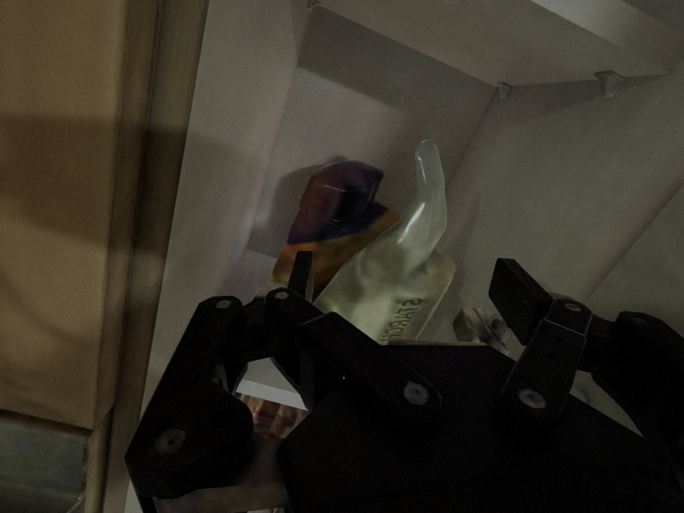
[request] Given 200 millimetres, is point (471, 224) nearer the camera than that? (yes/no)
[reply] No
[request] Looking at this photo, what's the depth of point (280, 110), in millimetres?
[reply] ~366 millimetres
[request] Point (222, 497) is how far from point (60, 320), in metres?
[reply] ~0.15 metres
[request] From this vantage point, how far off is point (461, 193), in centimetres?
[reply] ~38 centimetres
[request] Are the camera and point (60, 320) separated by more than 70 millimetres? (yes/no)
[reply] Yes
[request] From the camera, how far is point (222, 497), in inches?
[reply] ~3 inches
